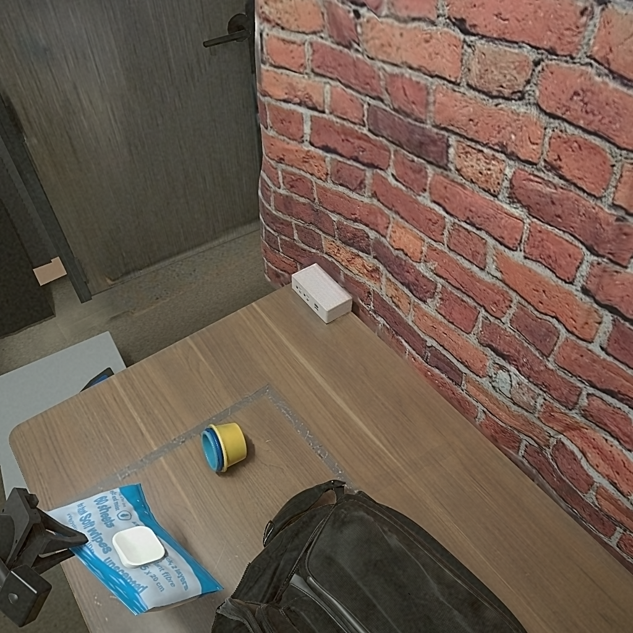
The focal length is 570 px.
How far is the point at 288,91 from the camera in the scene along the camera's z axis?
105.1 centimetres

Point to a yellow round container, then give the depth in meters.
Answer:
(225,433), 1.003 meters

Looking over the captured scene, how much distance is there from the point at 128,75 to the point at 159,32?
0.181m

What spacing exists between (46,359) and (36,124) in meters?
0.796

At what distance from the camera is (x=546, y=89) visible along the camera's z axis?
66.6cm

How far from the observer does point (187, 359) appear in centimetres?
120.5

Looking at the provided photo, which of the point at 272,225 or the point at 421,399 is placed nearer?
the point at 421,399

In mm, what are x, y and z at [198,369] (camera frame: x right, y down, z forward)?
(-248, 112, 1187)

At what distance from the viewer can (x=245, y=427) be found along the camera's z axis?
109.7 centimetres

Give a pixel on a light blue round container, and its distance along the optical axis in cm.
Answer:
[205, 439], 104.2 cm

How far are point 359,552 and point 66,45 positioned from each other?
1790 millimetres

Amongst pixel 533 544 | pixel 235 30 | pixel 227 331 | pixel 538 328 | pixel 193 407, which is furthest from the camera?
pixel 235 30

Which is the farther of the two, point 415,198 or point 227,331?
point 227,331

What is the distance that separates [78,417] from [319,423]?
1.560ft

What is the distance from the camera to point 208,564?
3.055ft

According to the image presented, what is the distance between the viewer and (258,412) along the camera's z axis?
1119mm

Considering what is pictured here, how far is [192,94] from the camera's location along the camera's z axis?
84.46 inches

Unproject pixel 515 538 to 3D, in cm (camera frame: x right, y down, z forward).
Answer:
(33.6, 37.3, 95.5)

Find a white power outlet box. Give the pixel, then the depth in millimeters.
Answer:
(316, 294), 1260 millimeters

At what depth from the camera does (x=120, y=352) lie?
7.570 ft
